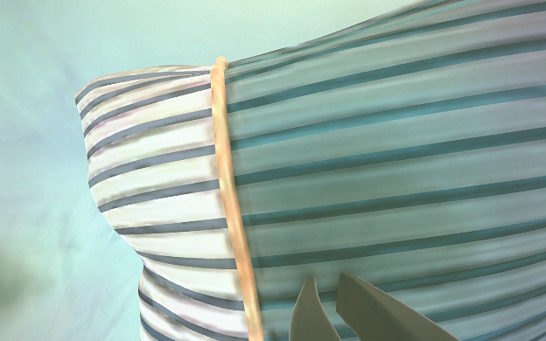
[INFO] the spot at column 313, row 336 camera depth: 58 millimeters
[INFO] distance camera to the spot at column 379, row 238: 102 millimeters
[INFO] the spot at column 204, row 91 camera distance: 125 millimeters
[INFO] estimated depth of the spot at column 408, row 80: 100 millimeters
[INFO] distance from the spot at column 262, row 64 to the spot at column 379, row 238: 142 millimeters
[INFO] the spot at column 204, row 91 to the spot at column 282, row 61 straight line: 62 millimeters
